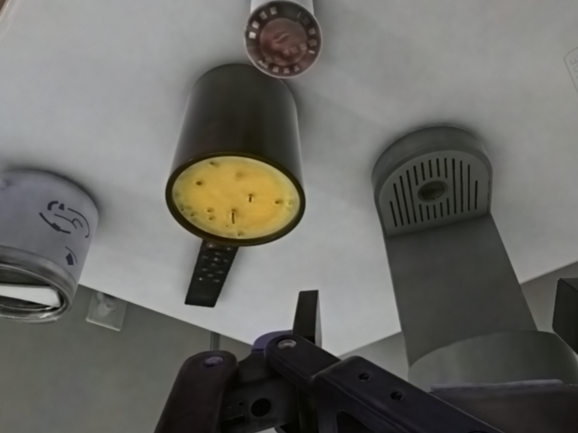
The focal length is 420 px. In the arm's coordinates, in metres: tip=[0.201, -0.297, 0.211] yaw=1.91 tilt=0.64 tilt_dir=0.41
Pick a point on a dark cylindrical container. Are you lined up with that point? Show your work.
Dark cylindrical container: at (229, 164)
Spot straight below the gripper: (363, 30)
Gap right in the image ≈ -0.095 m
Gap up in the image ≈ -0.027 m
Image right, in the arm's axes = (cos(yaw), sin(yaw)) = (cos(1.91), sin(1.91)) = (-0.333, 0.943)
Image up, in the arm's axes = (-sin(yaw), cos(yaw)) = (-0.943, -0.333)
Move = gap right × image right + gap up × image up = -0.095 × (-0.333, 0.943) + (-0.027) × (-0.943, -0.333) = (0.057, -0.081) m
Target = tip + move = (0.201, -0.297) + (0.057, -0.081) = (0.258, -0.378) m
Distance to move = √(0.057² + (-0.081)²) = 0.099 m
Lined up (within 0.02 m)? 0.099 ≥ 0.02, so no
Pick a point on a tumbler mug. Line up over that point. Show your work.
Tumbler mug: at (14, 226)
Spot straight below the gripper: (363, 30)
Gap right in the image ≈ -0.281 m
Gap up in the image ≈ -0.090 m
Image right, in the arm's axes = (cos(yaw), sin(yaw)) = (cos(1.91), sin(1.91)) = (-0.333, 0.943)
Image up, in the arm's axes = (-sin(yaw), cos(yaw)) = (-0.943, -0.333)
Move = gap right × image right + gap up × image up = -0.281 × (-0.333, 0.943) + (-0.090) × (-0.943, -0.333) = (0.178, -0.235) m
Target = tip + move = (0.201, -0.297) + (0.178, -0.235) = (0.379, -0.532) m
Distance to move = √(0.178² + (-0.235)²) = 0.295 m
Already lined up (within 0.02 m)? 0.295 ≥ 0.02, so no
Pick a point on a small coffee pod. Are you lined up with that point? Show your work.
Small coffee pod: at (281, 36)
Spot straight below the gripper: (363, 30)
Gap right in the image ≈ -0.054 m
Gap up in the image ≈ 0.024 m
Image right, in the arm's axes = (cos(yaw), sin(yaw)) = (cos(1.91), sin(1.91)) = (-0.333, 0.943)
Image up, in the arm's axes = (-sin(yaw), cos(yaw)) = (-0.943, -0.333)
Move = gap right × image right + gap up × image up = -0.054 × (-0.333, 0.943) + 0.024 × (-0.943, -0.333) = (-0.005, -0.059) m
Target = tip + move = (0.201, -0.297) + (-0.005, -0.059) = (0.196, -0.356) m
Distance to move = √((-0.005)² + (-0.059)²) = 0.059 m
Lined up (within 0.02 m)? 0.059 ≥ 0.02, so no
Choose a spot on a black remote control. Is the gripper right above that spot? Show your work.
Black remote control: at (205, 291)
Spot straight below the gripper: (363, 30)
Gap right in the image ≈ -0.196 m
Gap up in the image ≈ -0.295 m
Image right, in the arm's axes = (cos(yaw), sin(yaw)) = (cos(1.91), sin(1.91)) = (-0.333, 0.943)
Image up, in the arm's axes = (-sin(yaw), cos(yaw)) = (-0.943, -0.333)
Move = gap right × image right + gap up × image up = -0.196 × (-0.333, 0.943) + (-0.295) × (-0.943, -0.333) = (0.343, -0.087) m
Target = tip + move = (0.201, -0.297) + (0.343, -0.087) = (0.544, -0.384) m
Distance to move = √(0.343² + (-0.087)²) = 0.354 m
Lined up (within 0.02 m)? 0.354 ≥ 0.02, so no
